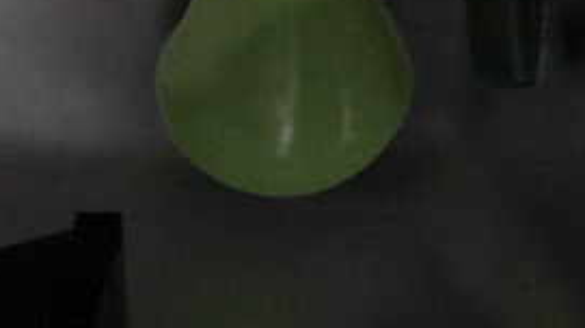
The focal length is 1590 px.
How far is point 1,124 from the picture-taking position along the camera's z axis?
23.1 cm

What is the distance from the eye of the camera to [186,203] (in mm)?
236

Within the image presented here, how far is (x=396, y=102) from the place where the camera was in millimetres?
210

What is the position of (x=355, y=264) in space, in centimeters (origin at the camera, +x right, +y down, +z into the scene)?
(0.9, 1.5, 23.3)

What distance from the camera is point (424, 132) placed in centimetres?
24.8

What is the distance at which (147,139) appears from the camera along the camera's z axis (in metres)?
0.24

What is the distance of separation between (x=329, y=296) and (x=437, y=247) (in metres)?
0.02

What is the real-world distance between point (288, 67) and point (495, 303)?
0.175ft

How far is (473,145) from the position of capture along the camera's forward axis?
0.809 ft

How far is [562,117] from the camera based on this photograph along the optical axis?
225mm

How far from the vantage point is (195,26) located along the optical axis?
0.678 ft

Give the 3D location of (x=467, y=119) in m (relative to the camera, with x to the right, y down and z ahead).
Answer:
(0.027, -0.007, 0.246)

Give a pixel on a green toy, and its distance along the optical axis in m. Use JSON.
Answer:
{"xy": [240, 65], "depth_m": 0.202}
